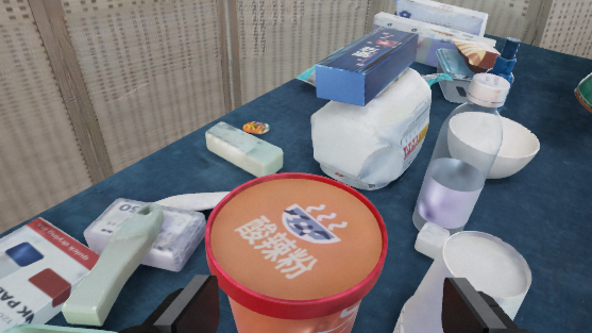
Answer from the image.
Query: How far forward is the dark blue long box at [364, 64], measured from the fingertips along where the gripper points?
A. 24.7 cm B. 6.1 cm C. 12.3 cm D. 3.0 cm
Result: A
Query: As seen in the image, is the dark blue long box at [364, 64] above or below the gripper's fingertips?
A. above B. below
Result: A
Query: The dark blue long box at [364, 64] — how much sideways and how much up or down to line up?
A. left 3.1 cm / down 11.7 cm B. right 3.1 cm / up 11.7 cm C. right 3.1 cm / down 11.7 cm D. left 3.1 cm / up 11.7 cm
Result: B
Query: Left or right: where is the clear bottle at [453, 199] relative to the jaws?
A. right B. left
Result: A
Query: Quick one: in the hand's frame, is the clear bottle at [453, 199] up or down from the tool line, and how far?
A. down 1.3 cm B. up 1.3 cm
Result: A
